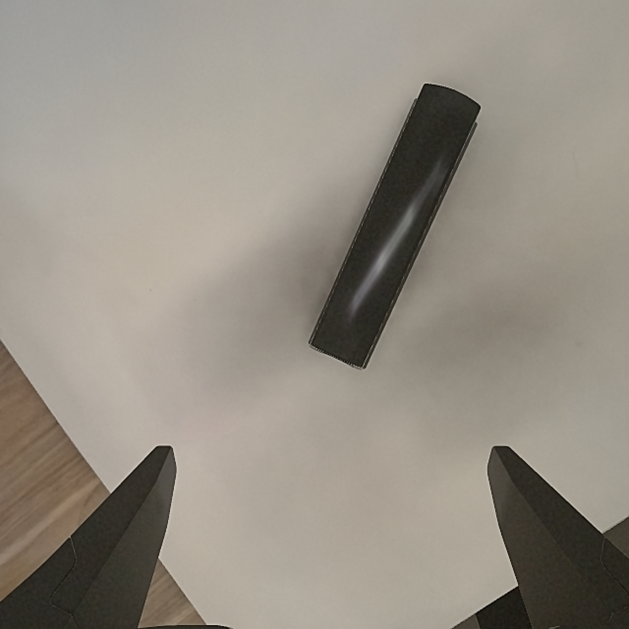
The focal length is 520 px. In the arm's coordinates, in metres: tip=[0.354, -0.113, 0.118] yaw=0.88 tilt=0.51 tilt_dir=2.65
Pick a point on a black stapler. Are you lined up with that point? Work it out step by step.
Black stapler: at (371, 250)
Where the gripper would land: (352, 364)
Gap right in the image ≈ 0.011 m
Gap up in the image ≈ 0.066 m
Image right, in the arm's axes = (cos(yaw), sin(yaw)) = (cos(0.88), sin(0.88)) = (0.637, 0.771)
Image up, in the arm's axes = (-sin(yaw), cos(yaw)) = (-0.771, 0.637)
Move = gap right × image right + gap up × image up = 0.011 × (0.637, 0.771) + 0.066 × (-0.771, 0.637) = (-0.044, 0.051) m
Target = tip + move = (0.354, -0.113) + (-0.044, 0.051) = (0.310, -0.062) m
Distance to move = √((-0.044)² + 0.051²) = 0.067 m
Lined up (within 0.02 m)? 0.067 ≥ 0.02, so no
